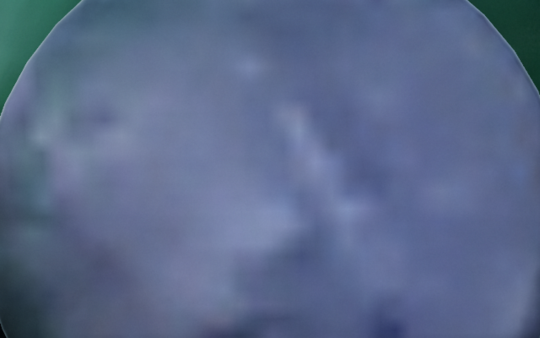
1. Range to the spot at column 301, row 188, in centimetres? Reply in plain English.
4.6 cm.
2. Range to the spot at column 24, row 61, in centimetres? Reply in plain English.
9.3 cm.
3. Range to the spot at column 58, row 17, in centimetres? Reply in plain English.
9.2 cm.
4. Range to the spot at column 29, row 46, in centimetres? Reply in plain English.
9.2 cm.
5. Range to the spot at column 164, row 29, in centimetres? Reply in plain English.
4.5 cm.
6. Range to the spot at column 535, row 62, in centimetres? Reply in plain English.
9.3 cm.
